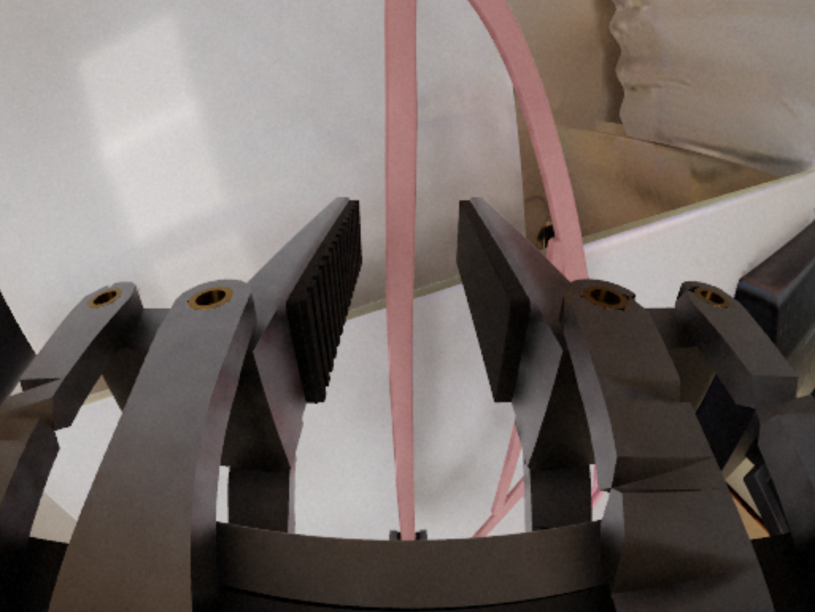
Is the gripper currently to the right of point (490, 19), so that it must move left? True or false?

False

What planar move lines the claw up with point (564, 201), no forward motion in inches? Leave out the unit. Positive means left and up.

(-2.3, +0.2)

In the eye-in-hand camera, how far vertically is point (388, 209) from the gripper's approach line in inches? Leave out the unit. Count up as positive.

+0.2

From the tips of the fingers, how far forward along the approach axis is point (564, 201) in inches? Leave out the unit.

1.0

